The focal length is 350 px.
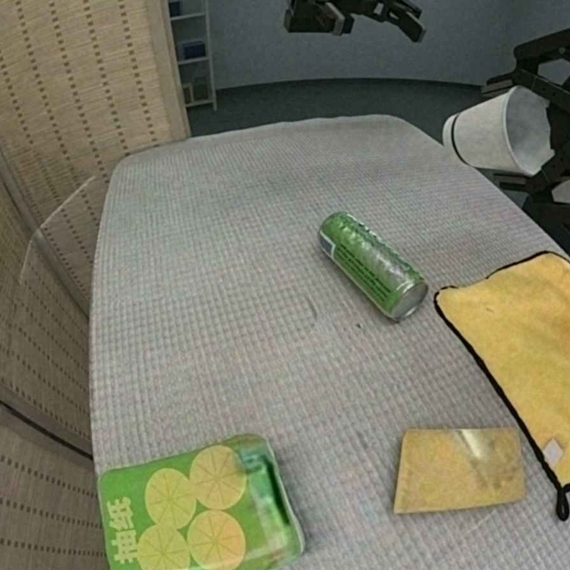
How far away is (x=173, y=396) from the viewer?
12.22 inches

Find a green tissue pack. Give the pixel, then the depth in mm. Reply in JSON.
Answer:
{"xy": [224, 514], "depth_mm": 184}

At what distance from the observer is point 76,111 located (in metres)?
0.574

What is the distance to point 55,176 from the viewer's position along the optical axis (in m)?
0.646

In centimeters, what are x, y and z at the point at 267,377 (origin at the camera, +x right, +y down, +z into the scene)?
(-1.7, 8.8, 32.3)

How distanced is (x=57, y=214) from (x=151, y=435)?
2.225ft

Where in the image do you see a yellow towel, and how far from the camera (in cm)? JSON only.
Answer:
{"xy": [562, 372], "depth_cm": 29.2}

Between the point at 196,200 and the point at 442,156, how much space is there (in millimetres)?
497

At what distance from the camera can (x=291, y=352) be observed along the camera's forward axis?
34.1cm

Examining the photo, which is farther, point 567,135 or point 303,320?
point 303,320

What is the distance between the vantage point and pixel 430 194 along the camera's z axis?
53.1cm

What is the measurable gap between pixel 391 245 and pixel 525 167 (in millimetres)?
229

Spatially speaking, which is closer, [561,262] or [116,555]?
[116,555]

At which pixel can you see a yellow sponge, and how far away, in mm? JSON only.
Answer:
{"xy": [428, 473], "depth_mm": 226}

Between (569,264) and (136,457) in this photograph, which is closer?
(136,457)

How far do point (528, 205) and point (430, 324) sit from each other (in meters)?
0.427

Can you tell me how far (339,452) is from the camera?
0.270 metres

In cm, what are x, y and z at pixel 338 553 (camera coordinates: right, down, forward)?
(3.6, 20.9, 21.0)

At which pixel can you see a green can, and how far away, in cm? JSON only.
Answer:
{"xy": [355, 245], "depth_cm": 36.8}

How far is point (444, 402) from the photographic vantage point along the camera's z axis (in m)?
0.293

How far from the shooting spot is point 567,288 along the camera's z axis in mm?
373
